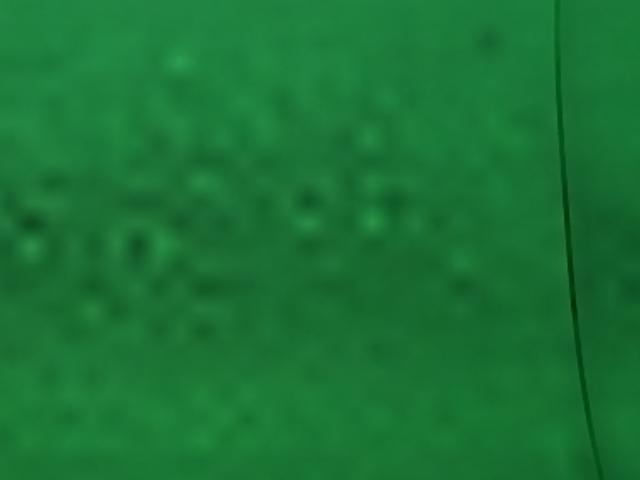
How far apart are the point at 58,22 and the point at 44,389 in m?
0.029

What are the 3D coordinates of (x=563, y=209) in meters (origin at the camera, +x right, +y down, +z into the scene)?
(0.018, -0.002, 0.105)

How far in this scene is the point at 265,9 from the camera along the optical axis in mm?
106

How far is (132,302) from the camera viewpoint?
100 millimetres

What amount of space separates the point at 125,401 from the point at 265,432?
0.010 m

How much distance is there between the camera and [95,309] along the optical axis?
100 mm

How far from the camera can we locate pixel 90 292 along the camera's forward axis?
0.100m

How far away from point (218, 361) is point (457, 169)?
2.3cm

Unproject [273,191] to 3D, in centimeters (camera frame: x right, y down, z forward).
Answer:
(-0.4, -0.4, 10.3)

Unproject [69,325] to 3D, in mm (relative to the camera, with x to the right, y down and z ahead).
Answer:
(-19, 6, 99)

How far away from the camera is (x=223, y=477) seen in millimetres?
97

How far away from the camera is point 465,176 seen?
105 mm

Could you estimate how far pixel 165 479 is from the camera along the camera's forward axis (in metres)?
0.097

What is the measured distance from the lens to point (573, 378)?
0.103m

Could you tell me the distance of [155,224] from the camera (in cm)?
10.2
